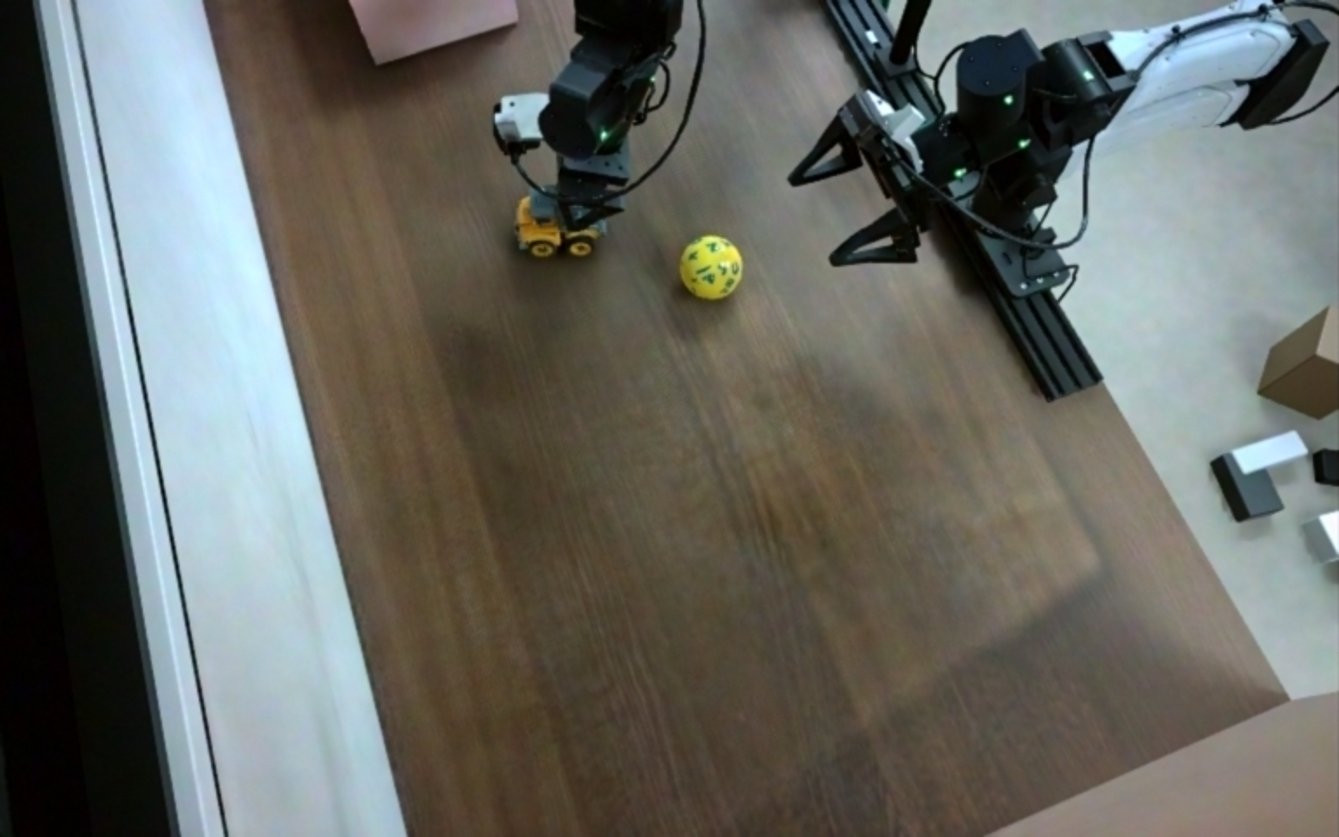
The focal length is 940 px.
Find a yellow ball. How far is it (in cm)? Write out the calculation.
Pixel: (717, 271)
Edges: (679, 267), (742, 267)
Size in the image = 742 - 679 = 63 px
Actual size ≈ 6.6 cm
Distance from the camera = focal length × actual size / size in the image = 940 × 6.6 / 63 = 98.5 cm
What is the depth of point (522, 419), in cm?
98.4
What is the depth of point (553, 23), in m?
1.177
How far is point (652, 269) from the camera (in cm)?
104.9
